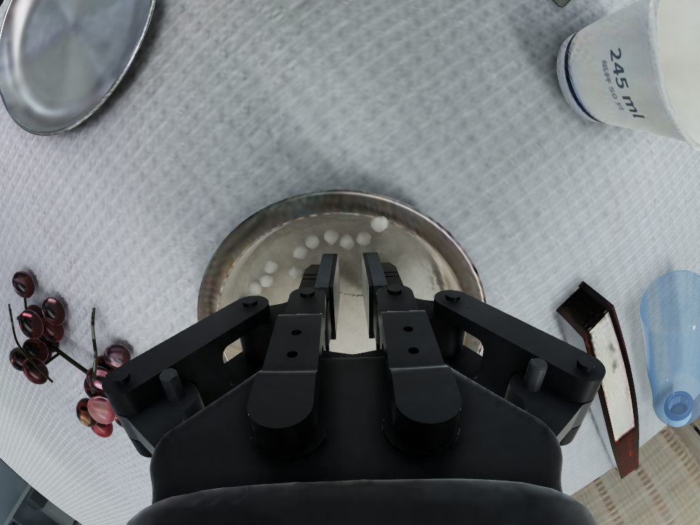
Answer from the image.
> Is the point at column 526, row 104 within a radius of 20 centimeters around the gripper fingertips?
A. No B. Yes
B.
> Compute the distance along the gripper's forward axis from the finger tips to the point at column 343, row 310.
0.8 centimeters.
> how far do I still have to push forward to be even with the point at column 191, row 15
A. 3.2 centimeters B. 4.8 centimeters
A.
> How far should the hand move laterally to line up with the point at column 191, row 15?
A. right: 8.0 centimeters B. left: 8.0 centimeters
B.
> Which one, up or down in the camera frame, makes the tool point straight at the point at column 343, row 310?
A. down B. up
A.
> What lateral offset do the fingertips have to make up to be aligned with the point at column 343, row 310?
Left: 0.3 centimeters.
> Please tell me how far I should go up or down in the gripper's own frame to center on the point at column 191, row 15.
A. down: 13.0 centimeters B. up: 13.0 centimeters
B.
